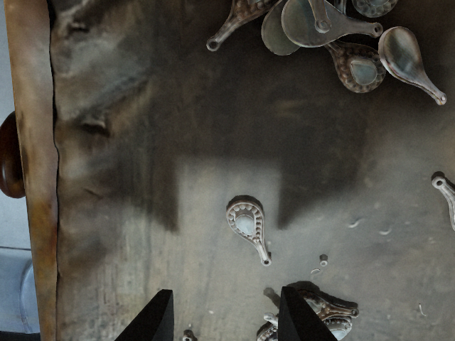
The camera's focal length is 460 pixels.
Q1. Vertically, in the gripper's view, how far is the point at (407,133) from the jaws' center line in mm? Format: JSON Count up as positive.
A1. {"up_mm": 38}

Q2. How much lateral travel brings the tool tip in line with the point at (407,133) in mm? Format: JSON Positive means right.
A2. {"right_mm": 45}

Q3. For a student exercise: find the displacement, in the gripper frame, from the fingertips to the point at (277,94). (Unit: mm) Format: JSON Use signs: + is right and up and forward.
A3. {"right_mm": 12, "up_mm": 47, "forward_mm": 23}

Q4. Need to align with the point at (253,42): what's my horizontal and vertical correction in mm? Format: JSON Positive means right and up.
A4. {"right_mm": 6, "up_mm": 60}

